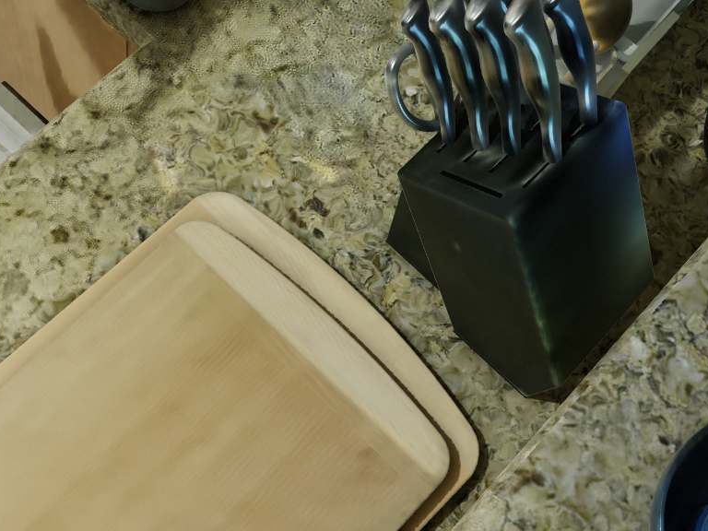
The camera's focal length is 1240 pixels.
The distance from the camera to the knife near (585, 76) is 0.843 meters.
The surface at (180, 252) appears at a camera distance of 0.987 meters.
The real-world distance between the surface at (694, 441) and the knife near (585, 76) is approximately 0.257 meters.
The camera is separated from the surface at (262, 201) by 1.049 meters.
